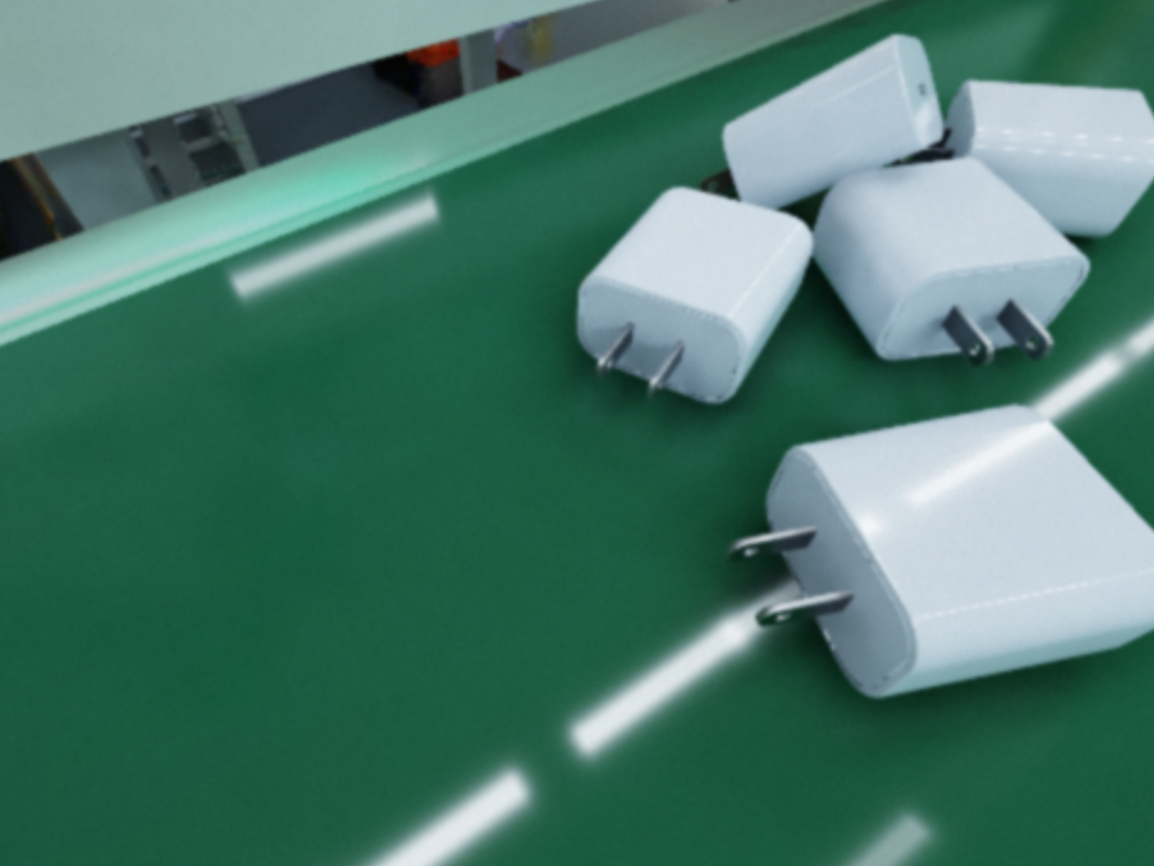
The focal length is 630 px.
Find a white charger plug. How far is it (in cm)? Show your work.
Position in the image: (879, 94)
Edges: (794, 86), (841, 179)
Size in pixels = √((841 - 794)² + (179 - 86)²) = 104 px
True size ≈ 2.6 cm
Distance = focal length · true size / size in pixels = 630 · 2.6 / 104 = 15.8 cm
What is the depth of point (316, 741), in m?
0.11
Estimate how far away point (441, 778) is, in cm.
10.8
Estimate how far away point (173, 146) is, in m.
0.79
